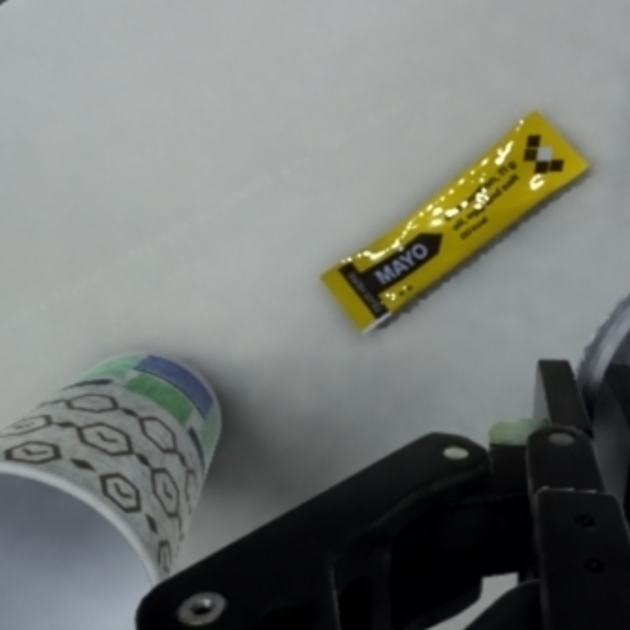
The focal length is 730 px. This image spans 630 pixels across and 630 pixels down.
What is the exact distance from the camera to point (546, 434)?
121mm

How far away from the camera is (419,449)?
0.119 metres

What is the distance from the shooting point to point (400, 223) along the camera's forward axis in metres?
0.288

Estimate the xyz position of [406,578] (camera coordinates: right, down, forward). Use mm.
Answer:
(16, 44, 124)

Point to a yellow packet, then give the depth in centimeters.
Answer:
(540, 151), 26.7 centimeters

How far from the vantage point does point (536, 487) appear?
4.20 inches

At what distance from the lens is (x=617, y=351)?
0.165 meters

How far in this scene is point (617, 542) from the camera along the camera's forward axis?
0.284ft

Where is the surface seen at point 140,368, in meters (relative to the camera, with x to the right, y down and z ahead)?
(-0.065, 0.021, 0.307)

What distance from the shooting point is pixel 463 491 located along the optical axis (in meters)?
0.113

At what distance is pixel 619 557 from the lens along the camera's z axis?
8.4 centimetres
